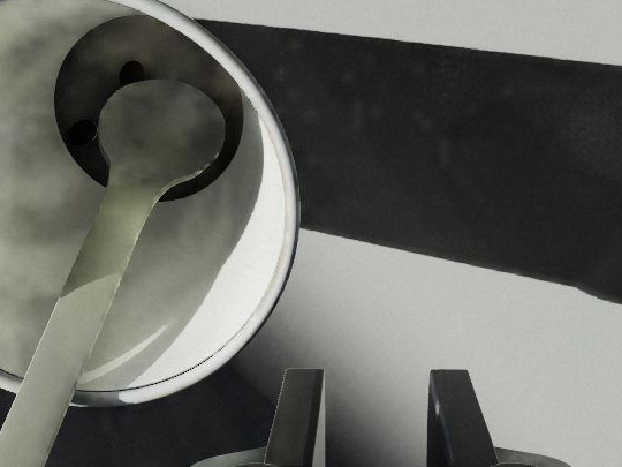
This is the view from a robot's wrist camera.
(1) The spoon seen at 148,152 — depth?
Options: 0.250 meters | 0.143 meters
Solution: 0.250 meters
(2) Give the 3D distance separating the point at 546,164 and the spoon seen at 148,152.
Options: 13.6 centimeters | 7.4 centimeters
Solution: 13.6 centimeters
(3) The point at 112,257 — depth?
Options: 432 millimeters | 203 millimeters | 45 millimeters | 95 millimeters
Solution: 203 millimeters
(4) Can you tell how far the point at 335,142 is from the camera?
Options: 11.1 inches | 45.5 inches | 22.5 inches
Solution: 11.1 inches
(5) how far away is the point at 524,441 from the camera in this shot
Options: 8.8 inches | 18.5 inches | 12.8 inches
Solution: 12.8 inches
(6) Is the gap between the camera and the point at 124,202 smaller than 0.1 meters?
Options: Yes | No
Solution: No
